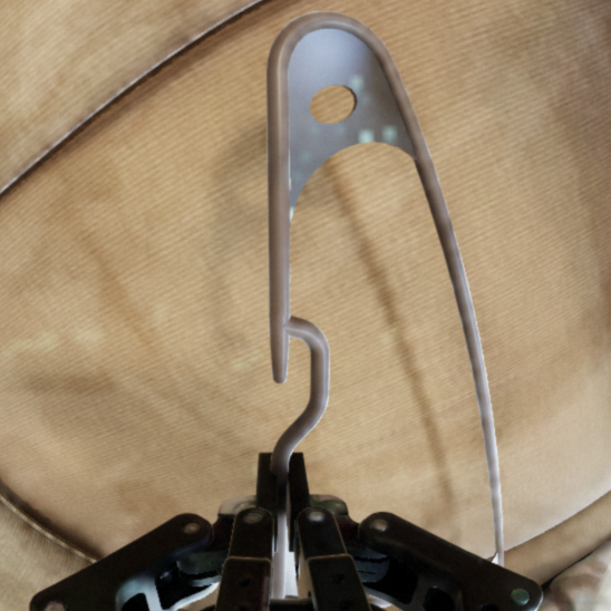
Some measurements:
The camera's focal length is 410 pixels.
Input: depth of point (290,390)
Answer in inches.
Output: 9.2 inches.
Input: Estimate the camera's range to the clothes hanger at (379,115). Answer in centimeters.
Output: 12.4 centimeters.
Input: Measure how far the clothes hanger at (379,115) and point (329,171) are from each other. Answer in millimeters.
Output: 65 millimeters.
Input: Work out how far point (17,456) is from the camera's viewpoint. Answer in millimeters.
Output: 249 millimeters.
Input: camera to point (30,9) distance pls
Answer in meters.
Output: 0.128 meters.
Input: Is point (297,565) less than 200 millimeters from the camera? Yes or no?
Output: Yes.
